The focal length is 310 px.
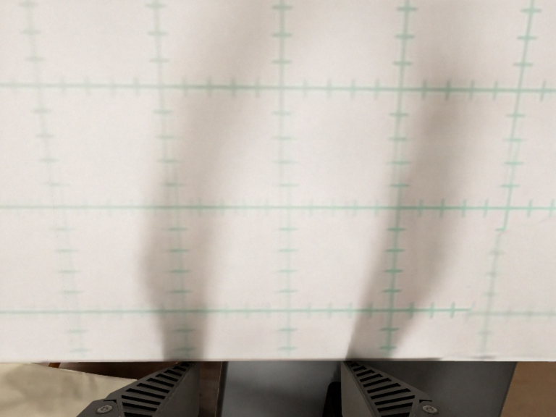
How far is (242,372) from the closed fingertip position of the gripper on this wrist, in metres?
0.498

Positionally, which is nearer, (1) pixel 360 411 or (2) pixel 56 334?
(1) pixel 360 411

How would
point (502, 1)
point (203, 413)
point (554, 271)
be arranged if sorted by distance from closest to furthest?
1. point (502, 1)
2. point (554, 271)
3. point (203, 413)

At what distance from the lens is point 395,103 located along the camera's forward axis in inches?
5.00

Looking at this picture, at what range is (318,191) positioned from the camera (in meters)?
0.133

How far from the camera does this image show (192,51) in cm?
12.2

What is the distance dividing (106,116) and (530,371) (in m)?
1.321

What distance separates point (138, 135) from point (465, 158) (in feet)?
0.452

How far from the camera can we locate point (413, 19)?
12.1cm

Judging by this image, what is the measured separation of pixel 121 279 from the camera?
0.454 ft

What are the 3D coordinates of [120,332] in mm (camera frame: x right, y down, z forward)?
(-73, 58, 143)

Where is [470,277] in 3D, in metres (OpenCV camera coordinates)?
(0.089, 0.032, 0.142)

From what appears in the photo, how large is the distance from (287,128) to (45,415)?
0.647 m

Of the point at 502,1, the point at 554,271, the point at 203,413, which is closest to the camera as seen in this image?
the point at 502,1

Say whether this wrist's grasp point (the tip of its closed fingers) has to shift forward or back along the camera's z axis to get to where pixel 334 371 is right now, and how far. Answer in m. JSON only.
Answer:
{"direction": "forward", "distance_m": 0.436}

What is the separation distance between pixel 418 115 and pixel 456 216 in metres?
0.048

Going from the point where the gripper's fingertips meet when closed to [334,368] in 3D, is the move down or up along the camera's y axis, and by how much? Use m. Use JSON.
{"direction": "down", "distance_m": 0.220}

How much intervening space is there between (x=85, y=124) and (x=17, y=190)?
41 millimetres

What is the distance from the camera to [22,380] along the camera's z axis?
0.517m

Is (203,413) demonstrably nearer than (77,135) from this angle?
No

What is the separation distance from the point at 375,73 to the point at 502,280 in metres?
0.110

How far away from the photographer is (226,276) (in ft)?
0.457

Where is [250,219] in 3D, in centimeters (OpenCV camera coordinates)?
(-1.2, 0.5, 13.5)

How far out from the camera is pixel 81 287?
0.138 metres

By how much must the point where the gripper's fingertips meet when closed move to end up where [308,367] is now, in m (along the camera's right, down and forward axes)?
(0.062, 0.219, 0.435)

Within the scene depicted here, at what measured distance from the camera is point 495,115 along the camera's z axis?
0.128 meters

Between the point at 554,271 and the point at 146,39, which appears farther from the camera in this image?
the point at 554,271
